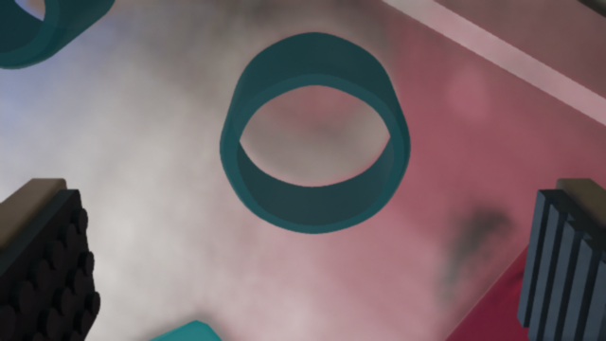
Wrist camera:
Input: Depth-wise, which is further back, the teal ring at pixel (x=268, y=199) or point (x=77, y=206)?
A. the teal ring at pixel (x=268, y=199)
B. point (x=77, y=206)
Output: A
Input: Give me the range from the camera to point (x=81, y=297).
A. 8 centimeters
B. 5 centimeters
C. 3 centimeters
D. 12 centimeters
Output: A
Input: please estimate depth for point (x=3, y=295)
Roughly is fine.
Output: 6 centimeters.
